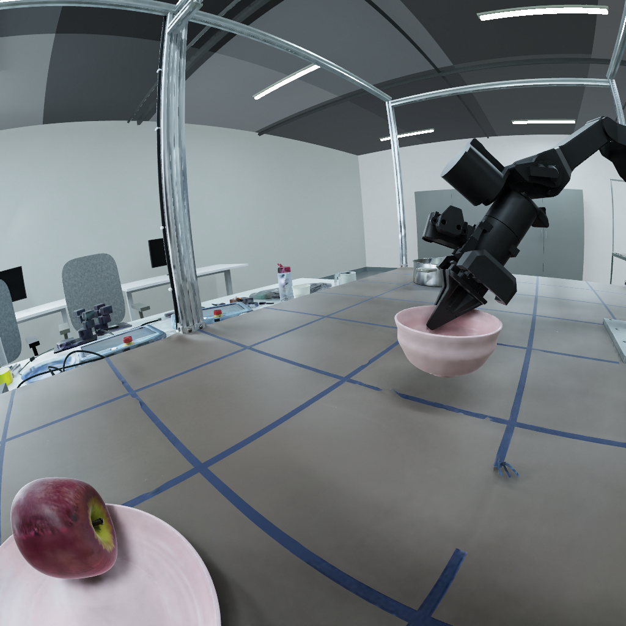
> At what distance from the camera does the drinking bottle seen at (287, 282) appear? Answer in a sentence.
The photo places the drinking bottle seen at (287, 282) at a depth of 132.1 centimetres.
> At what distance from the camera does the dark red apple seen at (71, 544) appear? Answer in a sentence.
The photo places the dark red apple seen at (71, 544) at a depth of 10.3 centimetres.
> At what distance from the camera does the pink bowl seen at (469, 329) appear? Answer in a sentence.
The photo places the pink bowl seen at (469, 329) at a depth of 34.2 centimetres.
> At what distance from the camera does the point at (248, 549) appear? Answer in a sentence.
The photo places the point at (248, 549) at a depth of 17.6 centimetres.
